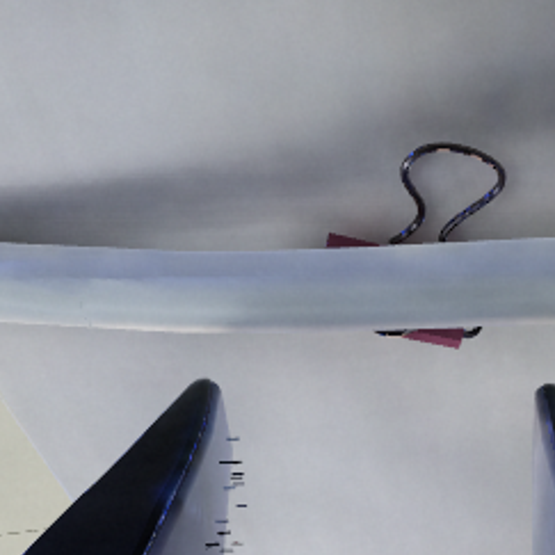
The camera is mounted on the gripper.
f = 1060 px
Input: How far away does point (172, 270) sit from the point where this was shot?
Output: 0.098 m
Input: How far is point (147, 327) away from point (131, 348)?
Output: 0.022 m
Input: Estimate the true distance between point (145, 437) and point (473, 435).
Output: 0.051 m
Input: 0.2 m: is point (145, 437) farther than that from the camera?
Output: no
